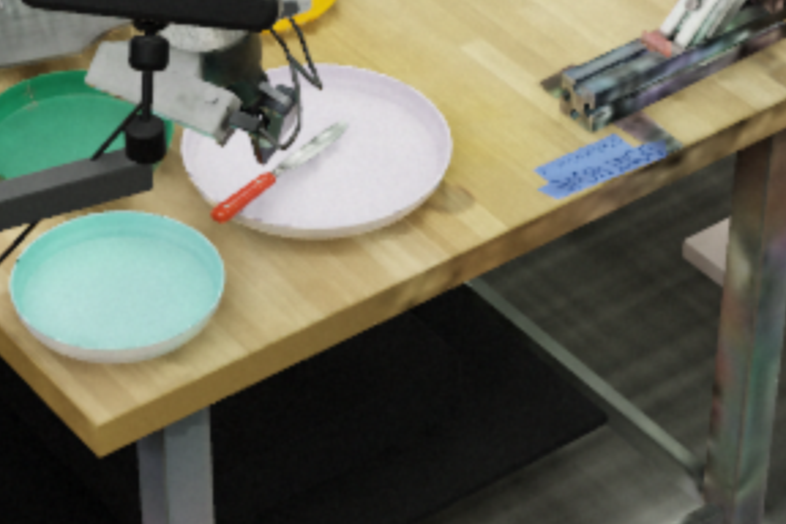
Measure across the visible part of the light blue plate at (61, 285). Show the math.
Physical size ≈ 18.4 cm
Edges: (8, 286), (223, 286)
Apparent size = 223 - 8 = 215 px
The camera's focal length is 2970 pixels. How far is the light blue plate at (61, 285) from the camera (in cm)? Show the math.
Distance from the camera = focal length * physical size / apparent size = 2970 * 18.4 / 215 = 254.2 cm
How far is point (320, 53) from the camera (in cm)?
282.8
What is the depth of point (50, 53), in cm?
280.8
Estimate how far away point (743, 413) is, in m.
3.06
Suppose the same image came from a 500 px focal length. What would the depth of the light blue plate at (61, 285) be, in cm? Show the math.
Distance from the camera = focal length * physical size / apparent size = 500 * 18.4 / 215 = 42.8 cm
